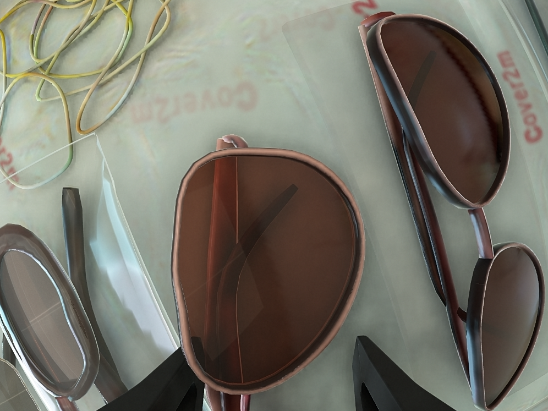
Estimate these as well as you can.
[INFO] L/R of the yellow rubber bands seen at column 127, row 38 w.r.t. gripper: left
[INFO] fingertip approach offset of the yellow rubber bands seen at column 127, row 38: 5 centimeters
